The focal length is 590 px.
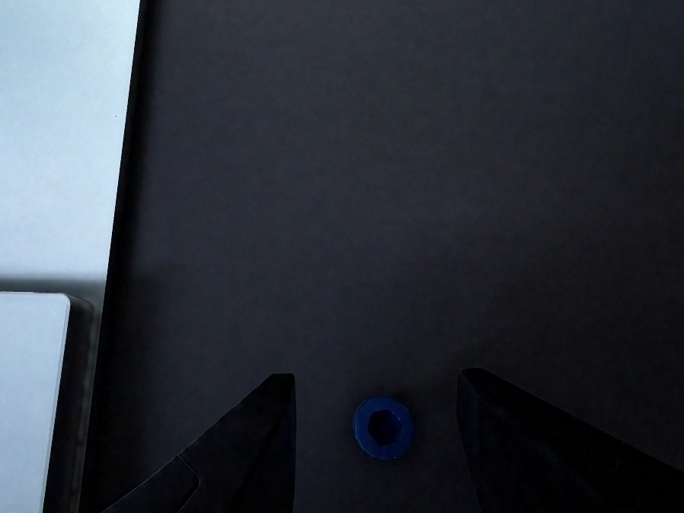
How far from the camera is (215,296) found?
156 mm

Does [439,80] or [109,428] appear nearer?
[109,428]

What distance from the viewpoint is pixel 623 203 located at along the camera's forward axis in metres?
0.17

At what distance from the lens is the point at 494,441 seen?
88mm

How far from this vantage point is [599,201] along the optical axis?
6.51 inches

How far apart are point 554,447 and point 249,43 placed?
0.14 metres

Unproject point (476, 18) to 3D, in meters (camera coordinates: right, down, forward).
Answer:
(0.041, -0.072, 0.178)

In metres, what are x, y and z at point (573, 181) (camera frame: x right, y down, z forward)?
(0.065, -0.021, 0.166)

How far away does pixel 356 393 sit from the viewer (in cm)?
15.1

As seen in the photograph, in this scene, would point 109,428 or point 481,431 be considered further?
point 109,428

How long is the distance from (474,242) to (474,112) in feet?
0.13

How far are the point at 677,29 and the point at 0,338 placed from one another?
8.08 inches

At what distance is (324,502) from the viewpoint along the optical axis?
0.14m

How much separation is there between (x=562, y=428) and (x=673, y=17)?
0.16 m

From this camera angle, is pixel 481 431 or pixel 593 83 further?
pixel 593 83

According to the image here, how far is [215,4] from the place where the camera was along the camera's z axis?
0.18 metres

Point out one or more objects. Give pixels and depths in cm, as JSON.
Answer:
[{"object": "small blue cylinder", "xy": [376, 430], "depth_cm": 12.6}]

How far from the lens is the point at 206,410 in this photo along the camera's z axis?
0.15 metres
